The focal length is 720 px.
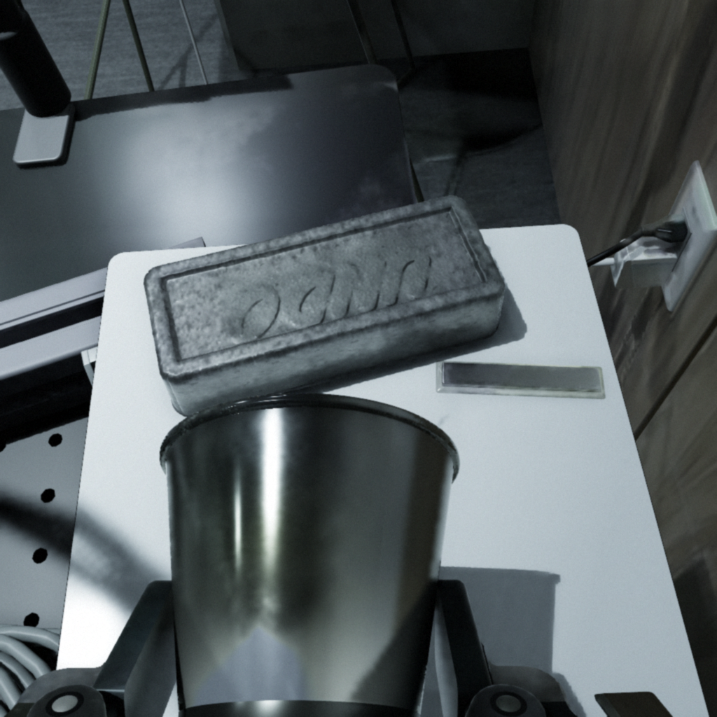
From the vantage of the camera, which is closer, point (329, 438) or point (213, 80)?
point (329, 438)

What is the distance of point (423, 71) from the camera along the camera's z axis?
4.896ft

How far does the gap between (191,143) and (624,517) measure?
1.005 feet

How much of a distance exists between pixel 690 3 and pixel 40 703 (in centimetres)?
78.9

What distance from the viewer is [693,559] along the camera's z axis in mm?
754

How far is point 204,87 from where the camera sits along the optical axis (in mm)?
432

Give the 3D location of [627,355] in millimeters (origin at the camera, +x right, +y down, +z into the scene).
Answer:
(354, -4, 942)

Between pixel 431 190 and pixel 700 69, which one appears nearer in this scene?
pixel 700 69

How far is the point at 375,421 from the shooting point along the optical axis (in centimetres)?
14.8

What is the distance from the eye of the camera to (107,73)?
1572 millimetres

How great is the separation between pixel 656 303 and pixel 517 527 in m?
0.657

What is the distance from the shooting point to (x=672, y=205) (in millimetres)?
759

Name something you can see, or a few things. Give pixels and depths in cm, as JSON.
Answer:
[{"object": "metallic cup", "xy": [323, 613], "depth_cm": 13.1}, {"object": "dark grey eraser", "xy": [227, 332], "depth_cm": 25.3}]

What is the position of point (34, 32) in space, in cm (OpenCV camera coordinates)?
(-17.5, -17.6, 38.7)

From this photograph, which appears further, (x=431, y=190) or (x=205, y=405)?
(x=431, y=190)

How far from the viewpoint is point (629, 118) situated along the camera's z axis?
2.890 feet

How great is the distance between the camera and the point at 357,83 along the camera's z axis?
0.424 m

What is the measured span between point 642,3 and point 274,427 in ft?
2.828
